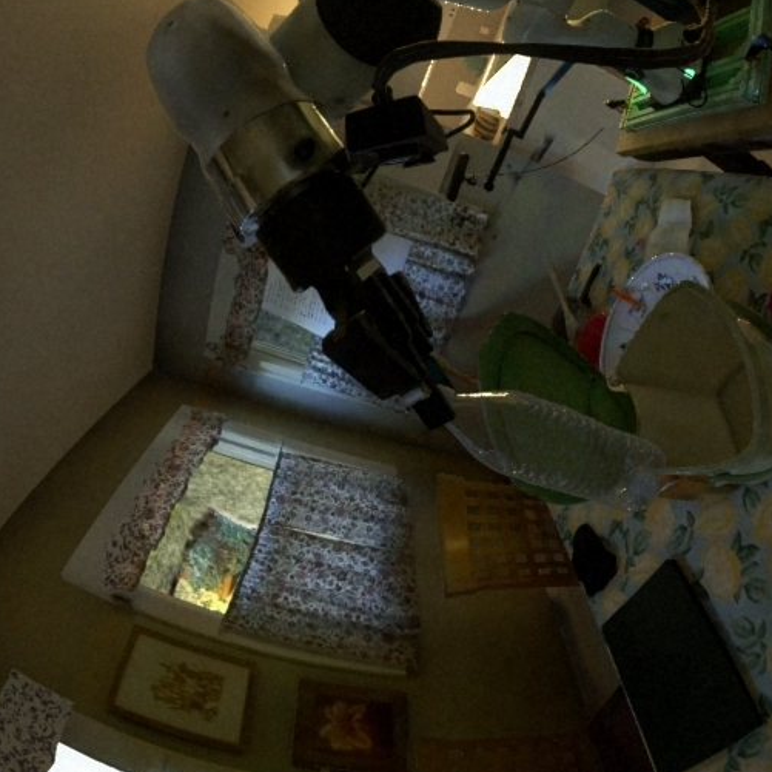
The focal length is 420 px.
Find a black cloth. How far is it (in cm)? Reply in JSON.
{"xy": [600, 572], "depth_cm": 70.8}
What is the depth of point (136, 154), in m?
1.41
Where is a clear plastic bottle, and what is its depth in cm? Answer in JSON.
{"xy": [570, 456], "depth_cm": 27.8}
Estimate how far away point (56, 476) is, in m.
1.28
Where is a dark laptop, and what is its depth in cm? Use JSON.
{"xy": [649, 634], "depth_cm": 53.5}
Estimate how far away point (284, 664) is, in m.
1.09
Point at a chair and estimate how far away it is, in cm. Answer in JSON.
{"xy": [627, 758], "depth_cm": 65.4}
